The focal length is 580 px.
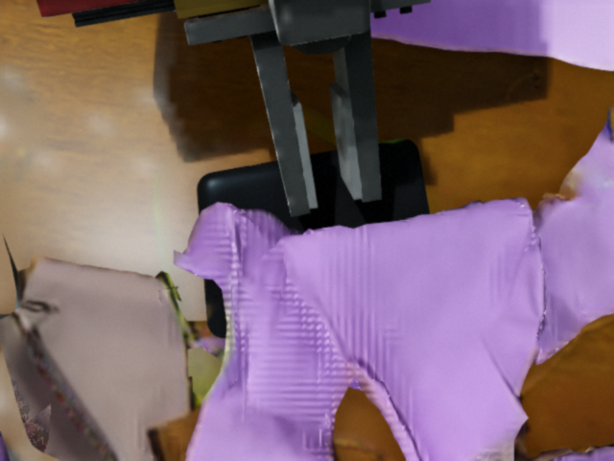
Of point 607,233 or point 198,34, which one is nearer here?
point 198,34

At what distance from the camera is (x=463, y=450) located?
198mm

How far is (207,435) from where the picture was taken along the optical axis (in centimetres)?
20.2

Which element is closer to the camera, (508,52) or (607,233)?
(607,233)

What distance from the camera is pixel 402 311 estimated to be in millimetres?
197

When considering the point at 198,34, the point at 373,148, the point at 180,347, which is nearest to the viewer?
the point at 198,34

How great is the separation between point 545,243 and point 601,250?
0.081 feet

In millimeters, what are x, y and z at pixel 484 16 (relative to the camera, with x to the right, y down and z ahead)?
(77, -92, 252)

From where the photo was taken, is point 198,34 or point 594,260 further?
point 594,260

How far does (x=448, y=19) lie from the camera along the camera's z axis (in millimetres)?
252

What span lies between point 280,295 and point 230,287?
17 mm

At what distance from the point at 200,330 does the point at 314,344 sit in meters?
0.05

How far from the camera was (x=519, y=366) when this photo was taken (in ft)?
0.67

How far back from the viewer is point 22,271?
0.741ft

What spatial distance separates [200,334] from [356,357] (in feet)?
0.21

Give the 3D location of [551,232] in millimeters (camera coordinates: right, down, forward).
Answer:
(93, 1, 223)

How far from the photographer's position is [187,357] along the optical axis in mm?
216

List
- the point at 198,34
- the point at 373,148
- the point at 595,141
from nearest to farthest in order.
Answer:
the point at 198,34
the point at 373,148
the point at 595,141

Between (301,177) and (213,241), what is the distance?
3.6 centimetres

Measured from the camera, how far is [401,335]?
0.648 feet

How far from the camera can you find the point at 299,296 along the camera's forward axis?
0.19m

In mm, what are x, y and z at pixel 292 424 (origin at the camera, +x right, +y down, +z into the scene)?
(-5, 68, 204)

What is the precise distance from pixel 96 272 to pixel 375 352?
110 mm
